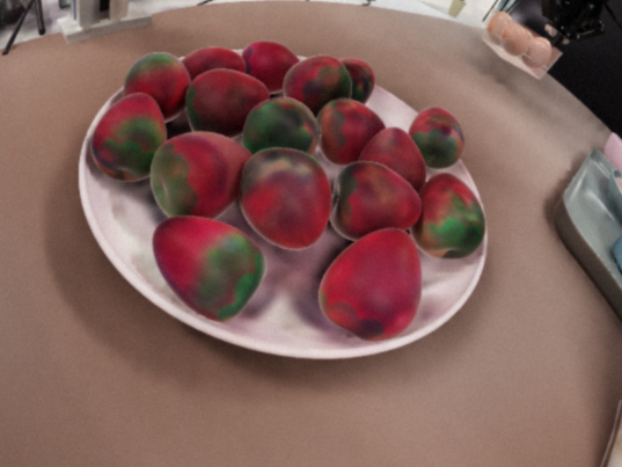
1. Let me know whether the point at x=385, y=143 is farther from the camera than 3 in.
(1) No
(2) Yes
(2) Yes
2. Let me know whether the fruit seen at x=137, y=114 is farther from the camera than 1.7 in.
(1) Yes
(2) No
(1) Yes
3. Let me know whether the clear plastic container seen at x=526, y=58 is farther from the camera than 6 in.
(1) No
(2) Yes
(2) Yes
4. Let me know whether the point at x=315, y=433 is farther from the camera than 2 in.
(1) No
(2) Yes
(2) Yes
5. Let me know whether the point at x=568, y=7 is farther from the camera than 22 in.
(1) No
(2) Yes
(1) No
